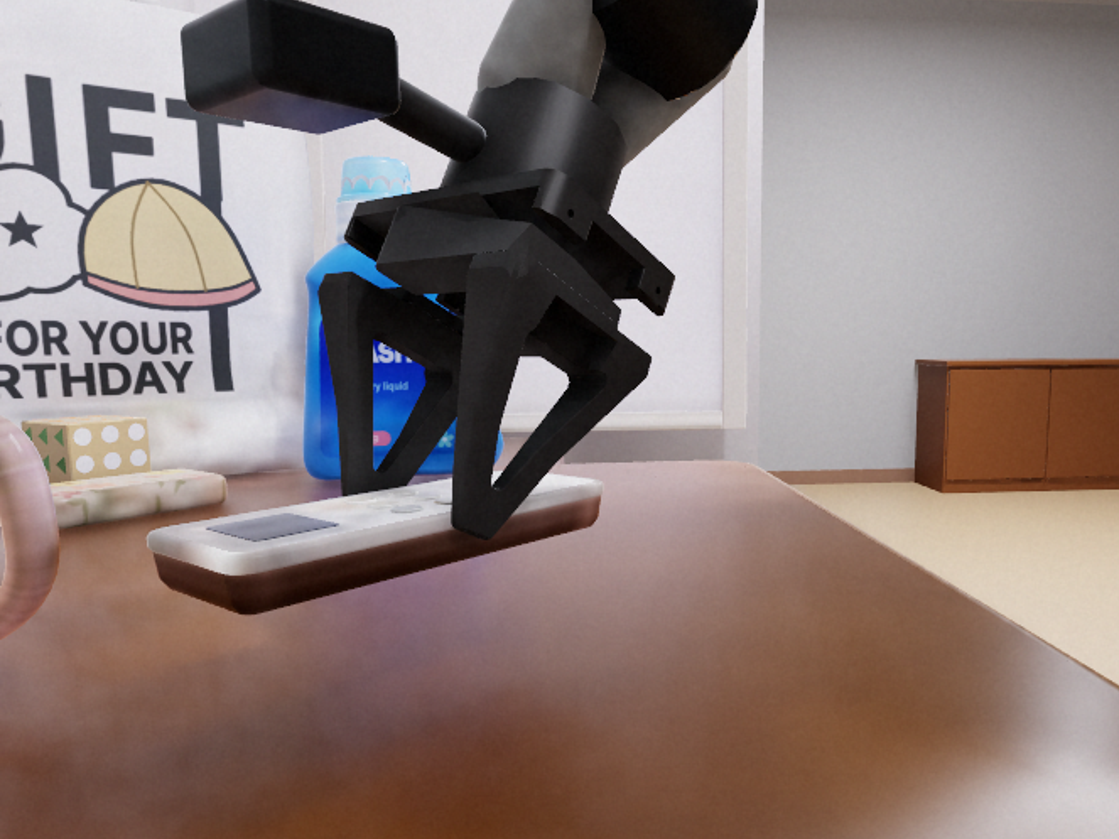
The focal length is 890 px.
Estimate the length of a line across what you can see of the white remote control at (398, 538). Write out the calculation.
Real size ≈ 13.4 cm
Edge pixels: (160, 579), (600, 504)
Size in the image = √((600 - 160)² + (579 - 504)²) = 446 px
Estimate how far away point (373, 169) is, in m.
0.654
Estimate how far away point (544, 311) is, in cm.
25.2
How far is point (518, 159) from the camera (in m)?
0.280
